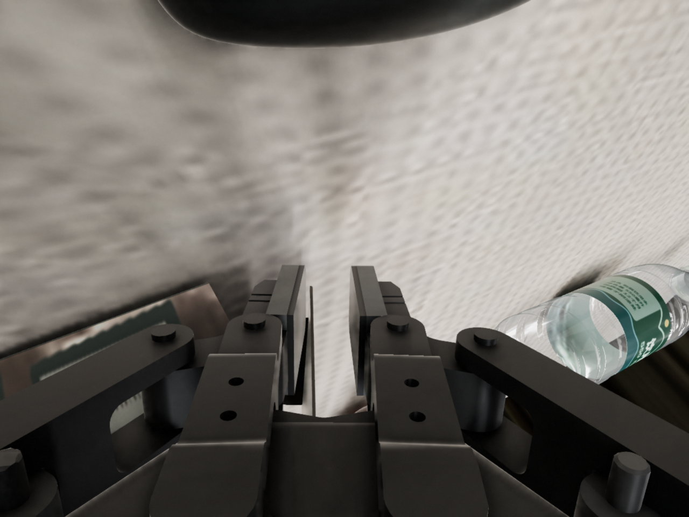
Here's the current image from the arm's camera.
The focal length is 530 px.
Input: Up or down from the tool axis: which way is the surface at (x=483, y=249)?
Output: Shift down.
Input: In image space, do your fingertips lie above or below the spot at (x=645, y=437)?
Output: The fingertips appear above the spot at (x=645, y=437) in the image.
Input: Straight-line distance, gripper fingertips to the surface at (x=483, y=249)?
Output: Around 0.127 meters, I'd say.
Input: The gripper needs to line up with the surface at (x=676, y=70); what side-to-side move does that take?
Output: I'd say 0.145 meters to the right.
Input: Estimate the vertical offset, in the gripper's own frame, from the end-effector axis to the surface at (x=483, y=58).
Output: Move the gripper 0.068 meters up.
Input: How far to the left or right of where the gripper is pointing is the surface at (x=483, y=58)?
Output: About 0.046 meters to the right.
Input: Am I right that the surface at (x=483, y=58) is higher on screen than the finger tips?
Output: Yes.
